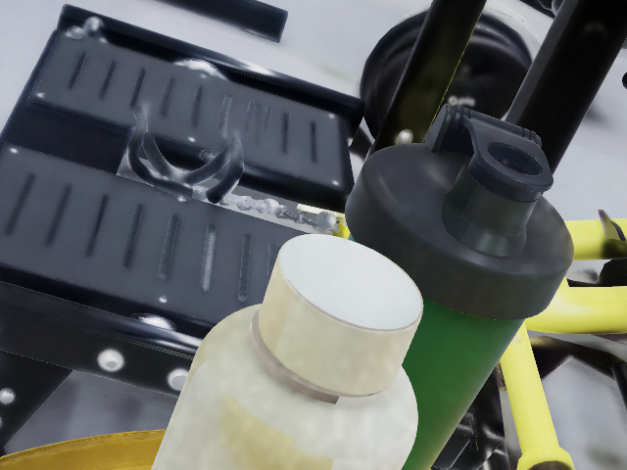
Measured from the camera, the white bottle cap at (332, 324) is 29 cm away.
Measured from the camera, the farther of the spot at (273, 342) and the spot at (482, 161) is the spot at (482, 161).
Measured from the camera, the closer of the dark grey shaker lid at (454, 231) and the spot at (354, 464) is the spot at (354, 464).
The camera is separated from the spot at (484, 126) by 44 cm.
